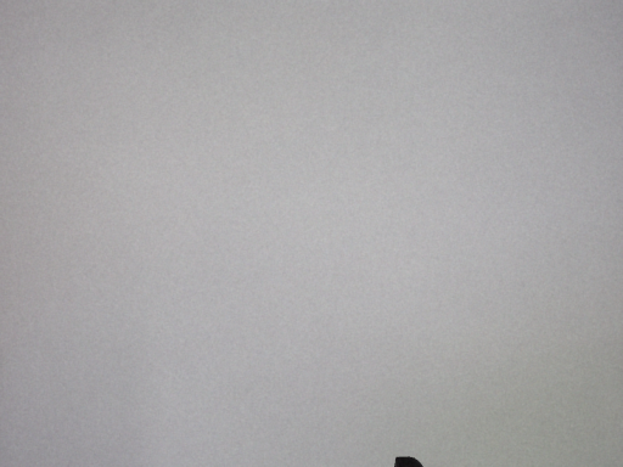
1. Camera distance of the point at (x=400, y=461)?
10.2 cm.
